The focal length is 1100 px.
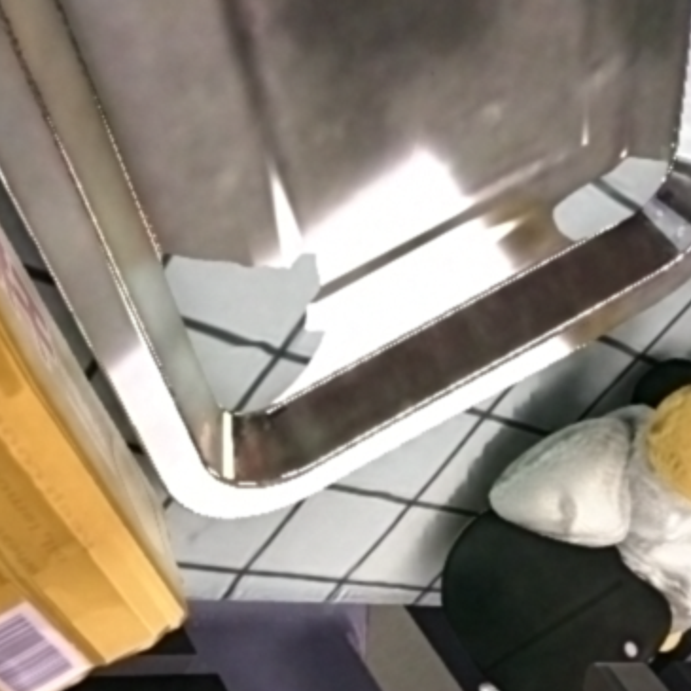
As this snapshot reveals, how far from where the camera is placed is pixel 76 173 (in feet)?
0.637

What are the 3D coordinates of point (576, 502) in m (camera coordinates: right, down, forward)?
(0.069, 0.047, 0.326)

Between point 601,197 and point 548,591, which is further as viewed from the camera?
point 548,591

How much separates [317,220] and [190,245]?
0.102 ft

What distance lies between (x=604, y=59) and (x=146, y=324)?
0.408 feet

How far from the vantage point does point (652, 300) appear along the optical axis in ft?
1.026

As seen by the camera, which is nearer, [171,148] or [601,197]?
[171,148]

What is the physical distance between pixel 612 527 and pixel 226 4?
0.639ft

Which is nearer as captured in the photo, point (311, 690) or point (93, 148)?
point (93, 148)

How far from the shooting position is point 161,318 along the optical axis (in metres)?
0.234

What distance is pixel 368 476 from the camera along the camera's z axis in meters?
0.327

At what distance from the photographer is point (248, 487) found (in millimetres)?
274

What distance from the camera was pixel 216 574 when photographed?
31.9 cm

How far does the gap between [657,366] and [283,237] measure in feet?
0.535

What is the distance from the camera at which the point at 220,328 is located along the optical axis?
0.838ft

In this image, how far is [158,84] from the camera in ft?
0.686

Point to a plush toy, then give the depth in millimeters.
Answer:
(637,551), 338 millimeters

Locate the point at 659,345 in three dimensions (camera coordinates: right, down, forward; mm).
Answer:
(102, 1, 364)
